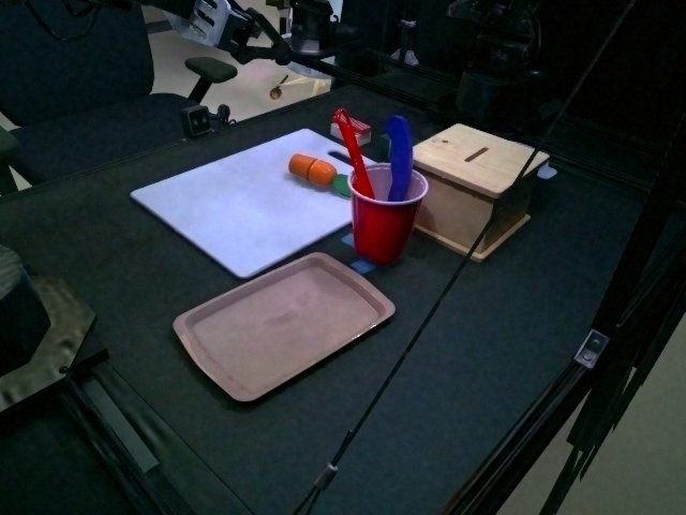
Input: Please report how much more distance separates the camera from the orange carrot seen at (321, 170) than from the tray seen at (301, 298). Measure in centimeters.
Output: Estimated 18.2 cm.
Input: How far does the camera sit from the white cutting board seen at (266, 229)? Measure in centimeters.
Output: About 75.5 cm.
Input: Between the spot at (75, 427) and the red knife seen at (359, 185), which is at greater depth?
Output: That's the red knife seen at (359, 185).
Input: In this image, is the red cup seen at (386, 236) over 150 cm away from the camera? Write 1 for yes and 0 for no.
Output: 0
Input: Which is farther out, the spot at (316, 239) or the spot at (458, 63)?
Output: Probably the spot at (458, 63).
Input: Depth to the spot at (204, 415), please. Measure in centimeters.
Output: Looks like 51.4 cm.
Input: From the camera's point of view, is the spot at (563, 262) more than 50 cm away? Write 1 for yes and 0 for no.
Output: 1
